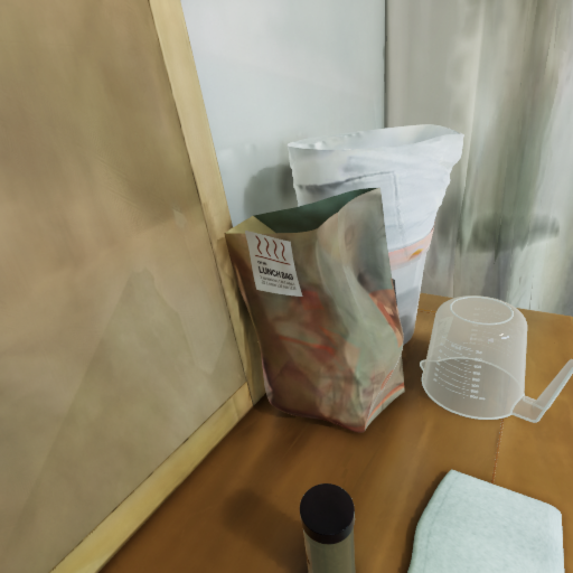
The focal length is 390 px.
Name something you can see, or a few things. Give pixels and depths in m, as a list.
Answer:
- paper bag [290, 266]: 0.412 m

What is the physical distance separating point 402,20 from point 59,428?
1.195 meters

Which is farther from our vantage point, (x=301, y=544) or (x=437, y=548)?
(x=301, y=544)

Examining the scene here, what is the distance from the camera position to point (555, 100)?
91.4cm

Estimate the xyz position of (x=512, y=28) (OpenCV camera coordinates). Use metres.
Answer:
(0.528, -0.604, 0.907)

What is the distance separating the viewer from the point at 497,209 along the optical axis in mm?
1053

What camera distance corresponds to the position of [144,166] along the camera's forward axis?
0.378 m

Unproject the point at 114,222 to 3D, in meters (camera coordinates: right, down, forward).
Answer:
(-0.158, -0.059, 0.356)

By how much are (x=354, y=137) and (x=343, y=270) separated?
13.36 inches

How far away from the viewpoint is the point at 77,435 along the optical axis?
0.341 meters

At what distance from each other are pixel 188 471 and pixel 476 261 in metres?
1.027

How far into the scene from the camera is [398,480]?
1.391 ft

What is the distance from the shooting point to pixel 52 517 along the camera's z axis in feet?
1.073

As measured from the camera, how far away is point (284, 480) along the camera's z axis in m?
0.438

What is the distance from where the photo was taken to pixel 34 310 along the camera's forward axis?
30.4 centimetres

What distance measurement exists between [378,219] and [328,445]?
281 millimetres

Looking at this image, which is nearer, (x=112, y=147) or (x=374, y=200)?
(x=112, y=147)

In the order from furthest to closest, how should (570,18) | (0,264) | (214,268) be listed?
(570,18) > (214,268) > (0,264)
